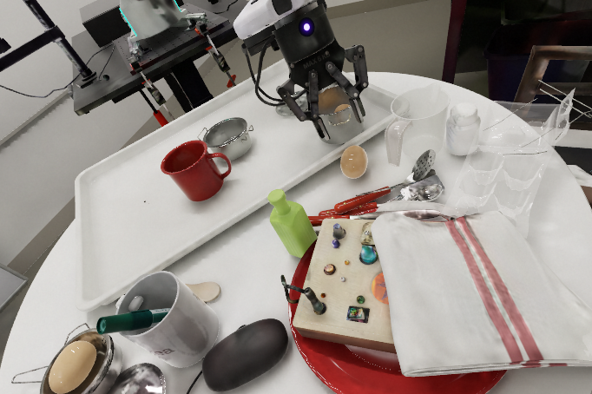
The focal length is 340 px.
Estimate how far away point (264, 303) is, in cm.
45.2
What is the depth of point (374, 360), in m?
0.359
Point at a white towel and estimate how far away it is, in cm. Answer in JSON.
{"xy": [489, 303], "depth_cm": 30.2}
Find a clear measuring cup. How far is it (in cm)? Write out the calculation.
Pixel: (407, 131)
Endpoints: (392, 120), (445, 128)
Size in pixels = √((445 − 392)² + (128 − 120)²) = 54 px
Actual size ≈ 8.2 cm
Depth = focal length × actual size ÷ size in pixels = 340 × 8.2 ÷ 54 = 51.6 cm
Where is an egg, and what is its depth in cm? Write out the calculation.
Pixel: (349, 158)
Endpoints: (354, 145), (354, 178)
Size in pixels = 178 − 145 = 33 px
Actual size ≈ 5.4 cm
Depth = focal length × actual size ÷ size in pixels = 340 × 5.4 ÷ 33 = 55.6 cm
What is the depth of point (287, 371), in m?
0.384
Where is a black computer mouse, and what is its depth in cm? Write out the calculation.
Pixel: (272, 341)
Endpoints: (218, 342), (244, 384)
Size in pixels = √((244 − 218)² + (384 − 342)²) = 49 px
Actual size ≈ 5.6 cm
Depth = focal length × actual size ÷ size in pixels = 340 × 5.6 ÷ 49 = 38.9 cm
